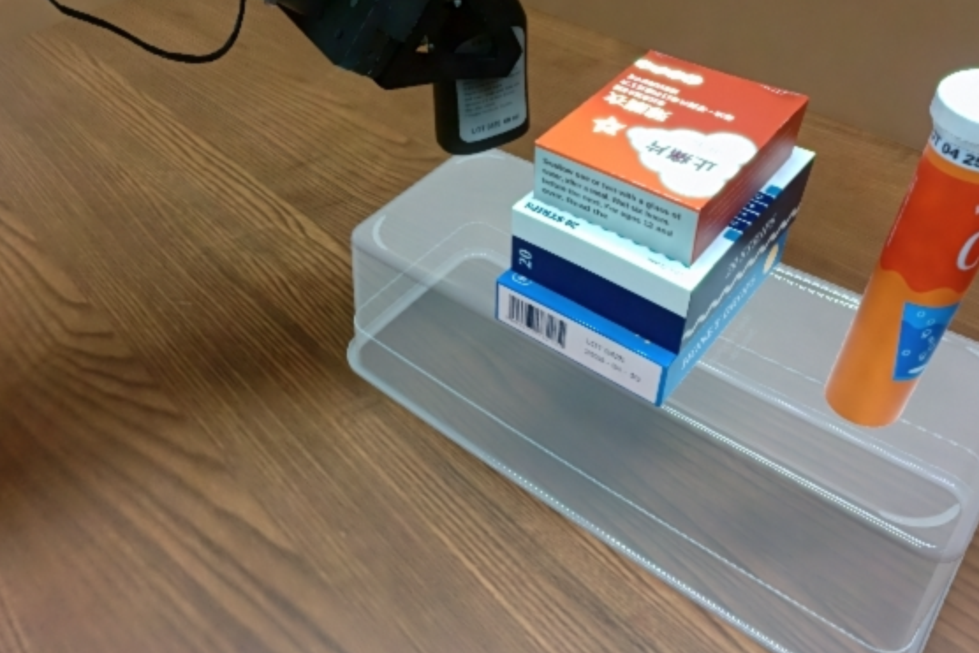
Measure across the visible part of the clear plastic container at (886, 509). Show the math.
Physical span: about 28.2 cm
Edges: (354, 283), (968, 544)
Span in pixels = sqrt((968 - 354)^2 + (544 - 283)^2) = 667 px
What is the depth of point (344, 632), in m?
0.368
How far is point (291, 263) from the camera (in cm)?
56.2
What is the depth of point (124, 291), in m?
0.554
